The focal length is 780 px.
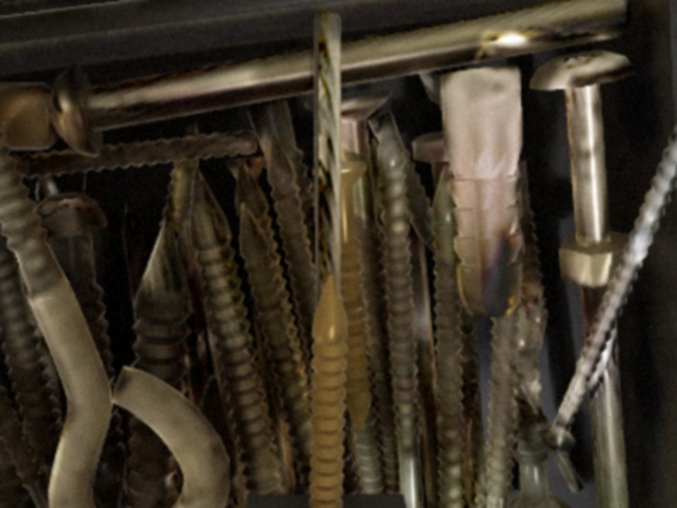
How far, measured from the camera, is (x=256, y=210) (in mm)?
99

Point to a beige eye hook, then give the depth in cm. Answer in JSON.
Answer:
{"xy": [175, 426], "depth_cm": 9.2}

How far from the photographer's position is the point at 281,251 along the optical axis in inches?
4.35

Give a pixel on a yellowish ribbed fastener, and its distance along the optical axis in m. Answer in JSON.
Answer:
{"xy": [329, 392], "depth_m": 0.076}

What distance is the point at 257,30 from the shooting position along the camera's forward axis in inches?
3.69

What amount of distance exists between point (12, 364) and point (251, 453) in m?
0.032

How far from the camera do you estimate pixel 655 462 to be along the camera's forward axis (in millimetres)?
104

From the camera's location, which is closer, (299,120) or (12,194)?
(12,194)

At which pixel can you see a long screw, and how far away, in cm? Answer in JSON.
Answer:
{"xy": [405, 366], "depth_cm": 10.1}

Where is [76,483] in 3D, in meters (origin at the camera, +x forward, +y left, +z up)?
(0.091, 0.031, -0.027)

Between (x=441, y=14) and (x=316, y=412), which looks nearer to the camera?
(x=316, y=412)

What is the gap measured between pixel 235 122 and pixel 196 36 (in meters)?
0.016

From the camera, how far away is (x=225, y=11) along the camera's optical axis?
0.081 meters

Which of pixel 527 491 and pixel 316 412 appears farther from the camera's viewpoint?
pixel 527 491

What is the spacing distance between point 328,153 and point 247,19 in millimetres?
17

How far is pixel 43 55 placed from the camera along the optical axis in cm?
9.2

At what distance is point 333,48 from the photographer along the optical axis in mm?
86

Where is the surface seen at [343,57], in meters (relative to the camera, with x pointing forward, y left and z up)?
(0.089, 0.000, 0.022)

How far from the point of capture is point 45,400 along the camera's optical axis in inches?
3.85

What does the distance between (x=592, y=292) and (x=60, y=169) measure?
0.221ft
